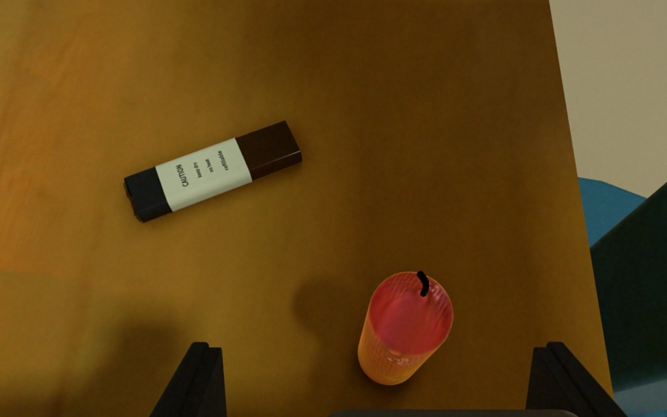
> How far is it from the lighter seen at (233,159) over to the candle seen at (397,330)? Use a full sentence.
The Euclidean distance from the lighter seen at (233,159) to the candle seen at (397,330) measures 13.5 cm.
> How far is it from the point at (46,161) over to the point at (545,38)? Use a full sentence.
The Euclidean distance from the point at (46,161) to the point at (545,38) measures 28.2 cm.
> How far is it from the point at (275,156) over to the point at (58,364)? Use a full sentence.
The Euclidean distance from the point at (275,156) to the point at (58,364) measures 13.2 cm.
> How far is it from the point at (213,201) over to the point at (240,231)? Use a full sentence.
The Euclidean distance from the point at (213,201) to the point at (240,231) measures 2.2 cm.
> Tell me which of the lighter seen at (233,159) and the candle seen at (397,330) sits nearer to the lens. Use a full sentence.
Between the lighter seen at (233,159) and the candle seen at (397,330), the one more in the foreground is the candle.
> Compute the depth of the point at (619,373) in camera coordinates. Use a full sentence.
The point at (619,373) is at a depth of 46.0 cm.
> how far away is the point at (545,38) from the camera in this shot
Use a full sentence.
Looking through the camera, the point at (545,38) is about 30.4 cm away.
